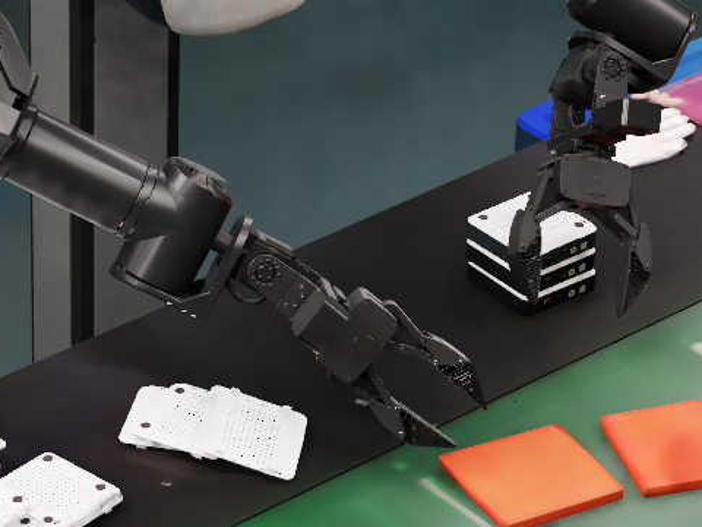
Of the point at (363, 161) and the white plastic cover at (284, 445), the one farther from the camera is the point at (363, 161).
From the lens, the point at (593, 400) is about 3.78 metres away.
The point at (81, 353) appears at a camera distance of 3.81 metres.
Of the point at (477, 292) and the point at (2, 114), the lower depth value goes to the point at (2, 114).
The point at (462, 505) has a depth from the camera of 3.61 metres.
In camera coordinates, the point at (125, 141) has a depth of 4.13 metres.
